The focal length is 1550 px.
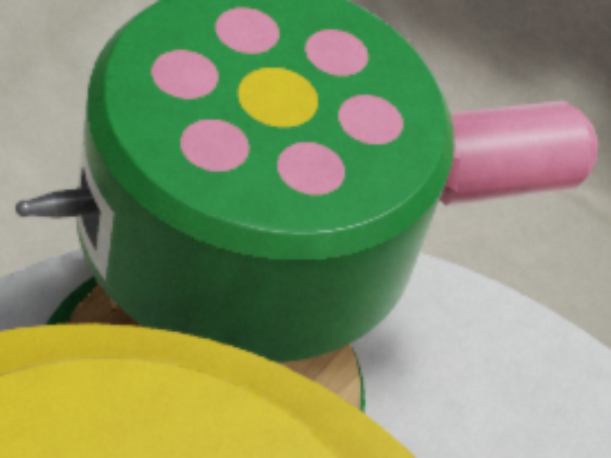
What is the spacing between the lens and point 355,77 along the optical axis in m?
0.22

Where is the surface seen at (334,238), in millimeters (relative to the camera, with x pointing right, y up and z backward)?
(4, -1, -199)

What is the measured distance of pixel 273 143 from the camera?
0.21 meters

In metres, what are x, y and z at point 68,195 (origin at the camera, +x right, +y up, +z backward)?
(-0.032, 0.005, -0.215)

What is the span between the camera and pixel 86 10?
0.44m

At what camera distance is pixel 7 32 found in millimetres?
428

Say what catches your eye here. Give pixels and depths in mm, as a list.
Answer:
- green hat (300, 190): 202 mm
- pink cylinder (551, 136): 233 mm

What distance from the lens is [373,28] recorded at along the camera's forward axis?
0.22m

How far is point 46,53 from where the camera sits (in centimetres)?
42.5

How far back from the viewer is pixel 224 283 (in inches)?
7.99

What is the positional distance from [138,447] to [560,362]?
0.16 metres

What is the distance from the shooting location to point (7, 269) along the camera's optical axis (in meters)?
0.38
